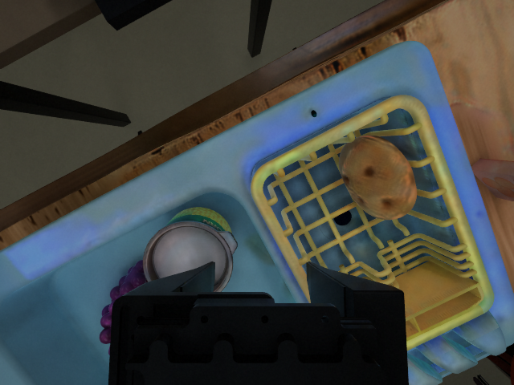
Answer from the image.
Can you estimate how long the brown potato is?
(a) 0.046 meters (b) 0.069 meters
(b)
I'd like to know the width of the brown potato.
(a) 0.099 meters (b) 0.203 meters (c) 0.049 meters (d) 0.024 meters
(c)
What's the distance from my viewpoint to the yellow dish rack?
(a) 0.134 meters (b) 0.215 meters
(b)
